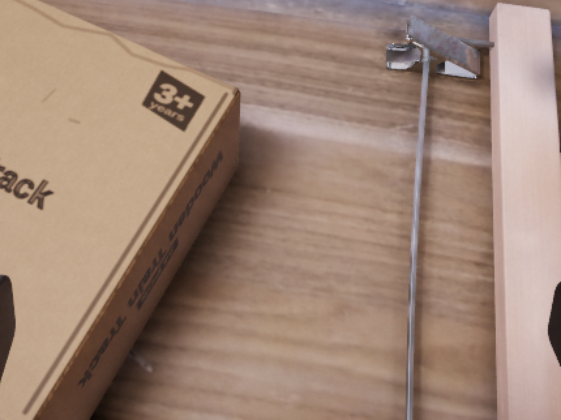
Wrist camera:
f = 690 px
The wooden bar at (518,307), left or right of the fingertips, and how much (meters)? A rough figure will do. 0.11 m to the right
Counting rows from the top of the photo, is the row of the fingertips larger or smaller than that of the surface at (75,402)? smaller
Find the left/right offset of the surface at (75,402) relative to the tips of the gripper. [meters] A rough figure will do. 0.06 m to the left
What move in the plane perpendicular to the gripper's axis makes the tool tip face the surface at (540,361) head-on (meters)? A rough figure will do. 0.12 m to the right; 0.11 m down
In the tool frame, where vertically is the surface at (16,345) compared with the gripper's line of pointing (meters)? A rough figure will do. 0.07 m down
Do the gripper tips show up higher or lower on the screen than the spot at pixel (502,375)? higher
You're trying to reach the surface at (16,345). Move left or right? left
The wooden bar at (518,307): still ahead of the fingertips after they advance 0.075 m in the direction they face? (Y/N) Y
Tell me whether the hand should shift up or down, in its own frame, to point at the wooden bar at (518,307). down
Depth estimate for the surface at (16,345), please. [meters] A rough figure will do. 0.23 m
